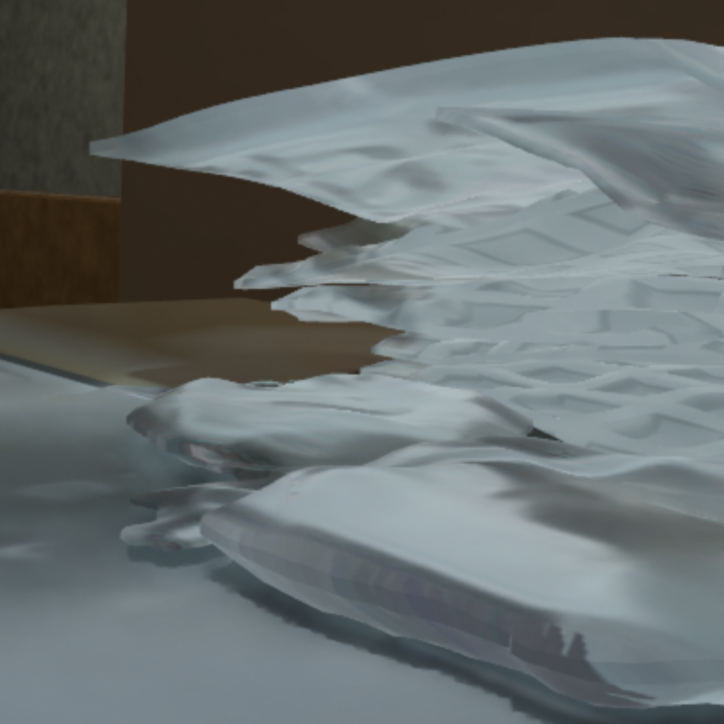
<question>How far off is point (683, 250) from point (625, 648)?
Options: 21 cm | 11 cm</question>
<answer>21 cm</answer>
<question>hey which is further back, point (314, 382) or point (407, 197)
Options: point (314, 382) | point (407, 197)</question>
<answer>point (314, 382)</answer>
<question>Point (567, 97) and point (407, 197): distance?
Options: 11 cm | 4 cm | 6 cm | 20 cm</question>
<answer>6 cm</answer>
<question>Tell me if point (605, 141) is farther away than point (683, 250).
Options: Yes | No</question>
<answer>No</answer>
<question>What distance separates point (567, 97) from the camera?
Options: 44 cm | 22 cm</question>
<answer>22 cm</answer>
<question>Report the depth value at point (625, 648).
Options: 15 cm | 7 cm | 1 cm | 3 cm</question>
<answer>15 cm</answer>
<question>Looking at this photo, what's the depth of point (245, 414)?
Options: 28 cm | 216 cm | 109 cm | 55 cm</question>
<answer>28 cm</answer>
<question>Please give distance of point (245, 414) from point (605, 141).
Options: 24 cm | 3 cm | 12 cm | 6 cm</question>
<answer>12 cm</answer>
